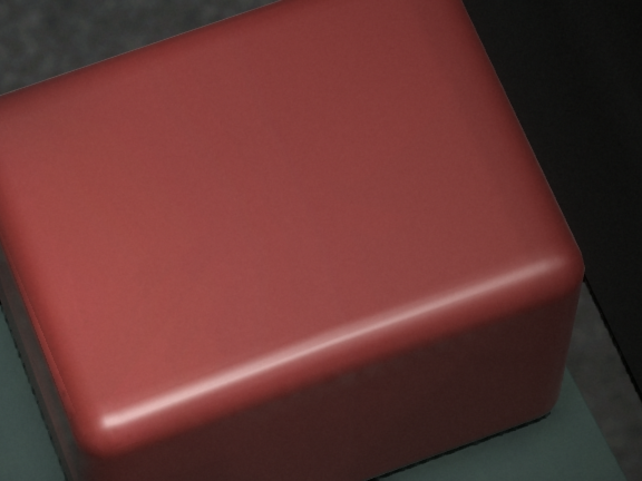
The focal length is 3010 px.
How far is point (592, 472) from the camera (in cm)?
57.6
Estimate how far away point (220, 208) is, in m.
0.527
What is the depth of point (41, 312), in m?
0.521
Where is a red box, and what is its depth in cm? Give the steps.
Pixel: (429, 303)
Edge pixels: (16, 344), (540, 166)
Apparent span = √((540 - 16)² + (344 - 166)²) = 553 px
Physical span ≈ 9.7 cm
Distance = focal length × physical span / apparent span = 3010 × 9.7 / 553 = 52.8 cm
